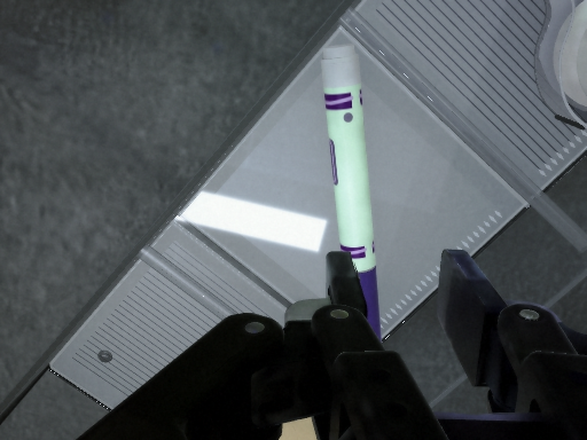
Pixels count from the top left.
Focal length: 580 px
**Checking: how far is the surface at (x=65, y=132) from my camera right now?
Options: 7.1cm | 24.3cm | 13.2cm | 44.9cm**
24.3cm

**What's the distance from my viewpoint to the surface at (x=165, y=383)?
Options: 83.0cm | 41.0cm | 10.0cm | 20.3cm**
10.0cm

**What's the camera depth reading for the surface at (x=104, y=28)?
Options: 10.3cm | 15.5cm | 23.4cm | 35.3cm**
23.4cm

**The surface at (x=24, y=173) closer than 10cm to the lens?
Options: No | Yes**
No

**From this vantage point, how far off is the surface at (x=211, y=8)?
Options: 60.0cm | 14.2cm | 37.1cm | 22.9cm**
22.9cm

**How far away from the viewer does the surface at (x=171, y=8) sit?
Options: 23.1cm | 43.3cm**
23.1cm

**Compute the norm of the vector from the surface at (x=165, y=383) to the surface at (x=337, y=122).
Options: 54.0cm | 15.0cm | 28.4cm**
15.0cm

**What's the camera depth reading for the surface at (x=337, y=122)?
Options: 22.8cm | 40.5cm**
22.8cm

